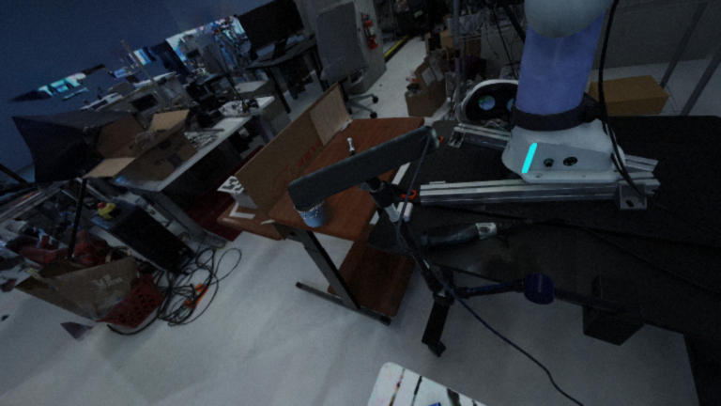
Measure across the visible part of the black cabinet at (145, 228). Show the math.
Physical span ≈ 26.1 cm
Edge pixels: (132, 248), (153, 217)
Apparent span = √((153 − 132)² + (248 − 217)²) = 37 px
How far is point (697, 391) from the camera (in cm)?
78.3
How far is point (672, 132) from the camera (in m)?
0.65
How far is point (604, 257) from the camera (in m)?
0.49
